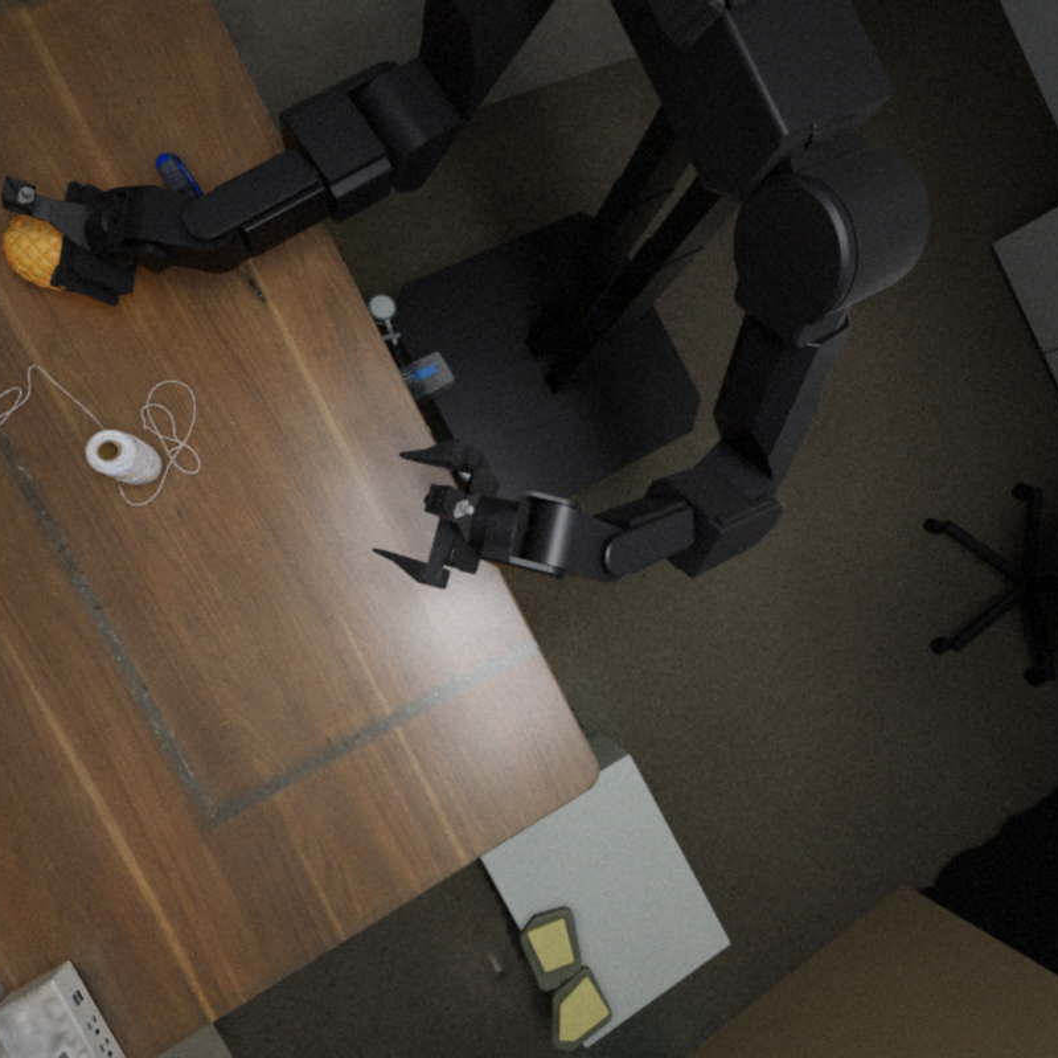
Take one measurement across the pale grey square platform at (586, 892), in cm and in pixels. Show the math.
Real span: about 41.0 cm
Edge pixels: (519, 929), (678, 844)
Span in pixels = sqrt((678 - 519)^2 + (929 - 844)^2) = 180 px
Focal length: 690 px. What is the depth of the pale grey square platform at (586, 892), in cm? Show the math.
Depth = focal length * real span / span in pixels = 690 * 41.0 / 180 = 157.2 cm
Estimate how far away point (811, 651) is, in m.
2.04
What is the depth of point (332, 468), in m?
0.92
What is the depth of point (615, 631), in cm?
190.1
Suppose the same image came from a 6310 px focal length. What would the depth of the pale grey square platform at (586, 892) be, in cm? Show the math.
Depth = focal length * real span / span in pixels = 6310 * 41.0 / 180 = 1437.3 cm
